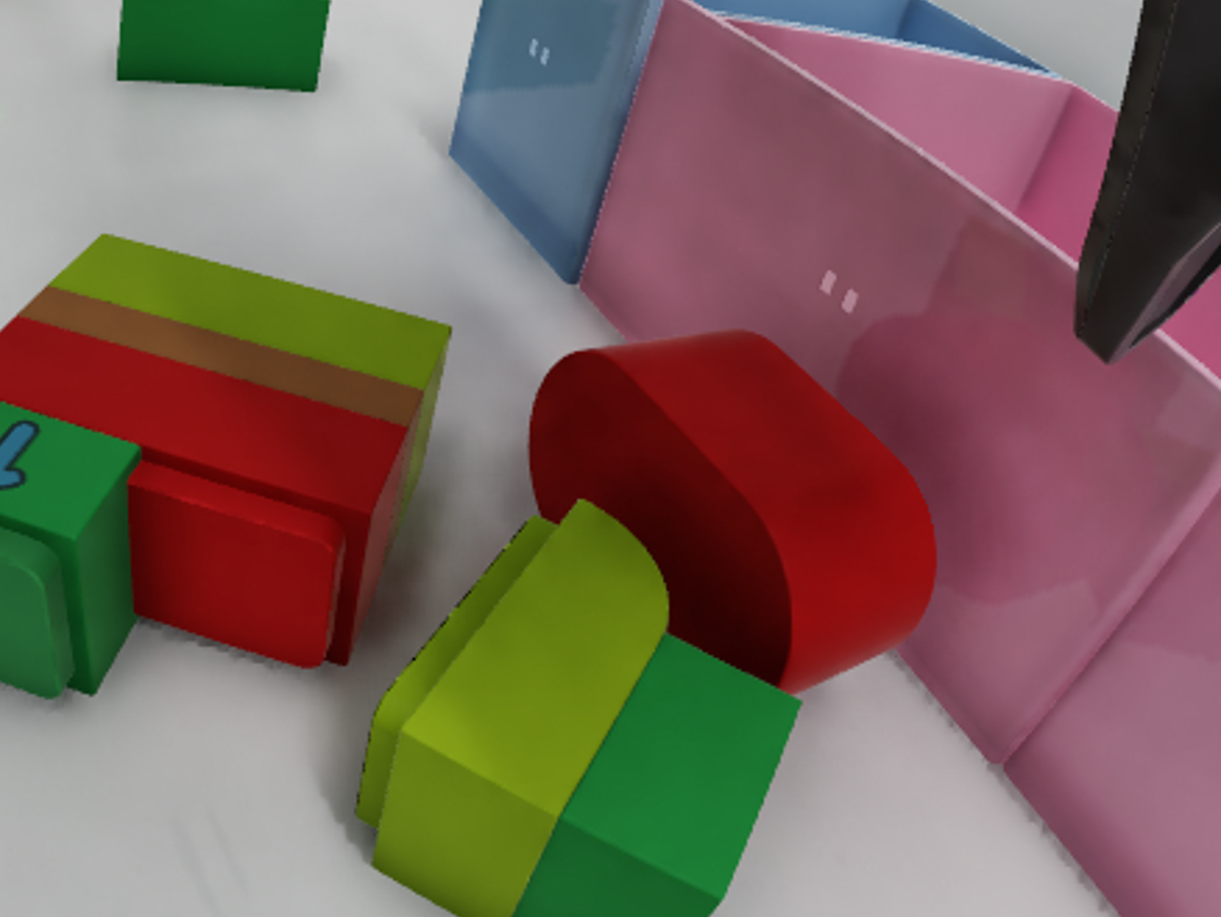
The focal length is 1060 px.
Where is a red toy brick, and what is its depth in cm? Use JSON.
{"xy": [285, 561], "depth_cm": 13.4}
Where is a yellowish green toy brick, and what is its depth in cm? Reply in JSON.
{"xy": [335, 316], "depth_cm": 16.5}
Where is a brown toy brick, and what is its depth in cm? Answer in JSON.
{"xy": [146, 333], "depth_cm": 15.0}
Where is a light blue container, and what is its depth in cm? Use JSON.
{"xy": [584, 51], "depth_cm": 23.5}
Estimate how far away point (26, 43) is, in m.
0.305
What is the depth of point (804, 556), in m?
0.135
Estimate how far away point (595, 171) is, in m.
0.239
